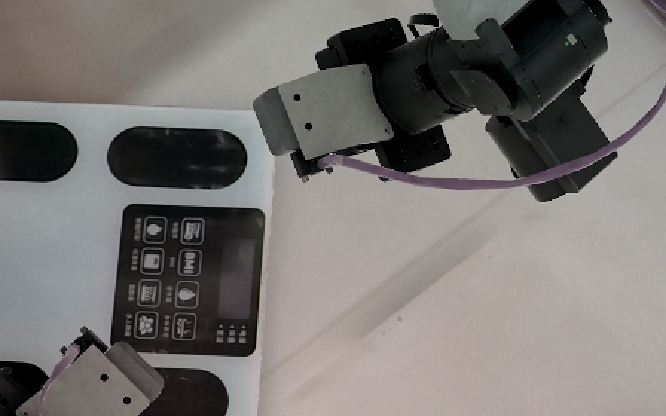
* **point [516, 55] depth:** 4.5 feet
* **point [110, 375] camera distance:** 4.7 feet
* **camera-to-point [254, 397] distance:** 5.2 feet
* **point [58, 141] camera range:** 5.4 feet
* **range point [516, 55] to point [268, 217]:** 1.0 feet
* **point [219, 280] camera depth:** 5.3 feet
